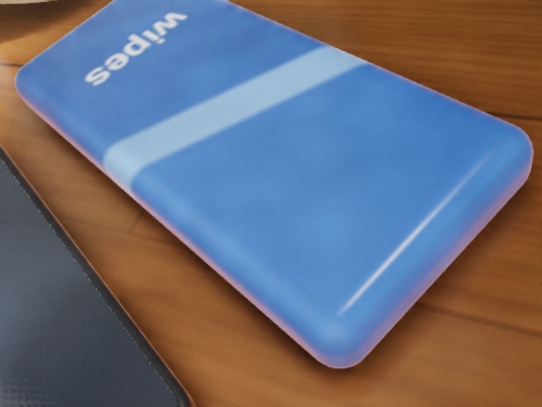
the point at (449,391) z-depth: 0.133 meters
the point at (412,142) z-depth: 0.150 meters
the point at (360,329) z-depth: 0.127 meters
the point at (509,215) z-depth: 0.156 meters
